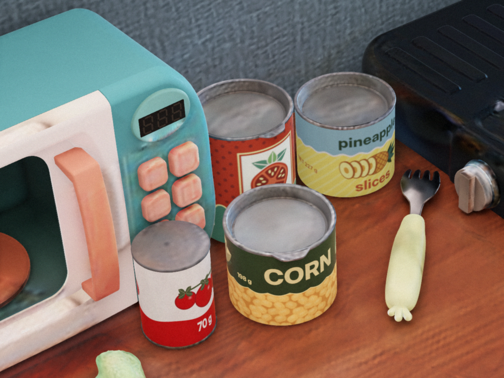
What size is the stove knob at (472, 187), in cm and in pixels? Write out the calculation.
Real span ≈ 3.0 cm
Edge pixels: (469, 165), (477, 211)
Span in pixels = √((477 - 469)² + (211 - 165)²) = 47 px
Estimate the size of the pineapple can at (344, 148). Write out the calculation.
Real span ≈ 8.6 cm
Edge pixels: (344, 71), (344, 197)
Span in pixels = 197 - 71 = 126 px
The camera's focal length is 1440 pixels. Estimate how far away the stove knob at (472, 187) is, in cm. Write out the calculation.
Depth = focal length · real span / span in pixels = 1440 · 3.0 / 47 = 91.9 cm
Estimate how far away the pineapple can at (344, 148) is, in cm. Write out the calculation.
Depth = focal length · real span / span in pixels = 1440 · 8.6 / 126 = 98.3 cm
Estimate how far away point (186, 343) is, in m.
0.837
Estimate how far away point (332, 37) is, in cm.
102.9
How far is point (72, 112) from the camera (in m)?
0.772
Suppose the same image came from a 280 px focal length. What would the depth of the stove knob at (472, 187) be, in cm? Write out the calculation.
Depth = focal length · real span / span in pixels = 280 · 3.0 / 47 = 17.9 cm
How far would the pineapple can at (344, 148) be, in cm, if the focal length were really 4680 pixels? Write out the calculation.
Depth = focal length · real span / span in pixels = 4680 · 8.6 / 126 = 319.4 cm
